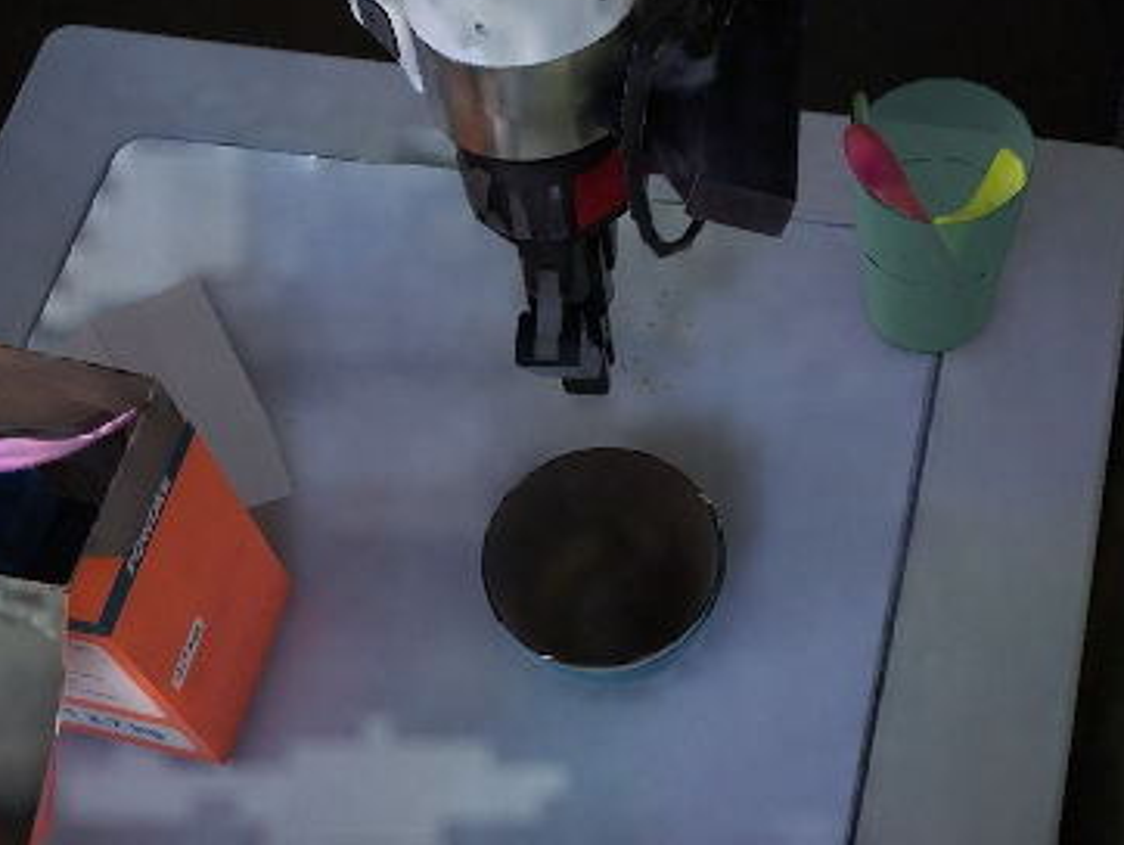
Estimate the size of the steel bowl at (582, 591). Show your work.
Actual span ≈ 11.6 cm
Edge pixels: (482, 560), (723, 560)
Apparent span = 723 − 482 = 241 px
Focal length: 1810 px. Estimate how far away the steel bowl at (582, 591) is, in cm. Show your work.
Distance from the camera = focal length × actual span / apparent span = 1810 × 11.6 / 241 = 87.1 cm
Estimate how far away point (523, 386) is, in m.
0.992
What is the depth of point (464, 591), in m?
0.936
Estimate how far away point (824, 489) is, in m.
0.937
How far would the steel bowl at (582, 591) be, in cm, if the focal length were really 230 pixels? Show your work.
Distance from the camera = focal length × actual span / apparent span = 230 × 11.6 / 241 = 11.1 cm
